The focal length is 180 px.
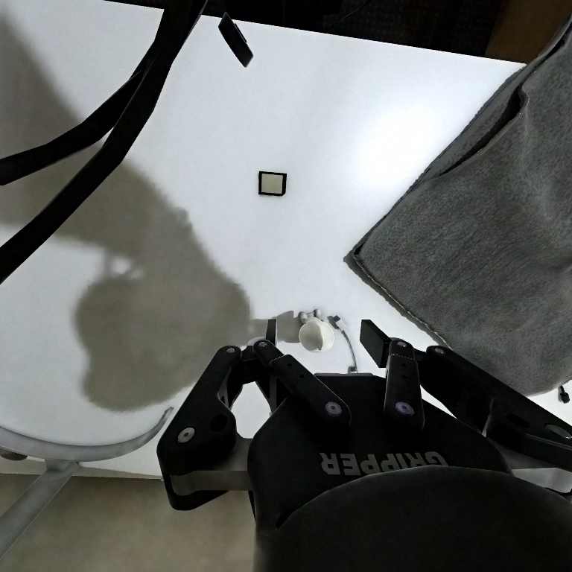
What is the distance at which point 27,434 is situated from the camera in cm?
34.6

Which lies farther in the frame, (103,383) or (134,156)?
(103,383)

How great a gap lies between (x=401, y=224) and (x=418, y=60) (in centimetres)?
15.5

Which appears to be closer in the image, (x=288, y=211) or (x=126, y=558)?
(x=288, y=211)

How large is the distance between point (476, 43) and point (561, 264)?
54.54 inches

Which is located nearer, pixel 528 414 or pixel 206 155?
pixel 528 414

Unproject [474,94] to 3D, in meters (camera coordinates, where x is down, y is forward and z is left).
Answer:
(-0.200, 0.189, -0.196)

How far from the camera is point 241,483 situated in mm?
58

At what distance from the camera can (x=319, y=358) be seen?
0.976ft

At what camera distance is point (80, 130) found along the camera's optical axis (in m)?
0.054

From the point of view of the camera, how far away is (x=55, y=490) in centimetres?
33.5

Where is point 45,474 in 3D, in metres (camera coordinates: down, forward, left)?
(0.353, 0.338, 0.451)

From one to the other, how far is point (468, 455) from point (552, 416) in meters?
0.042

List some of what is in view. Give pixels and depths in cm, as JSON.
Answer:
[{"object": "memory card", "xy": [265, 188], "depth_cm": 21.2}, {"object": "monitor", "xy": [50, 451], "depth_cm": 34.2}]

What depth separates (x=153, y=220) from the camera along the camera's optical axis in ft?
0.736

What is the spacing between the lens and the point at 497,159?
0.193 m

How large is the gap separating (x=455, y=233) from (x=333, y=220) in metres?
0.153

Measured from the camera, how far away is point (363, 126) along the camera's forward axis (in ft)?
0.644
